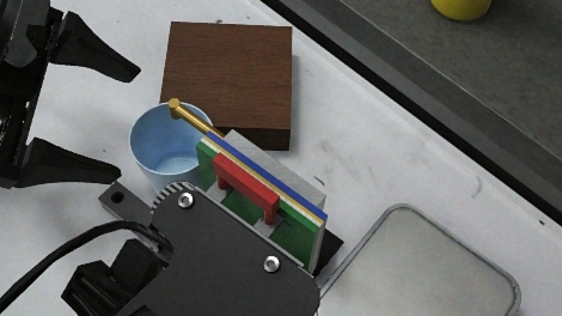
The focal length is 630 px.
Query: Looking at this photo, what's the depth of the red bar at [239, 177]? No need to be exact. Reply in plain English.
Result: It's roughly 46 cm from the lens.
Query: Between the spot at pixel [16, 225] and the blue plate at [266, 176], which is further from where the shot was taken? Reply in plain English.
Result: The spot at pixel [16, 225], by depth.
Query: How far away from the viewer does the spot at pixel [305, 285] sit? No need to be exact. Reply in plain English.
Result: I'd estimate 25 cm.
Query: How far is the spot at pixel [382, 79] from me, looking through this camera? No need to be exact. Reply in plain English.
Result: 70 cm.
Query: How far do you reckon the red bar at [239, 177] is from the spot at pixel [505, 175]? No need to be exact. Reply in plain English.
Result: 32 cm or so.
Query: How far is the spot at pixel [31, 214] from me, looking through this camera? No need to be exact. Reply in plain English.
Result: About 61 cm from the camera.
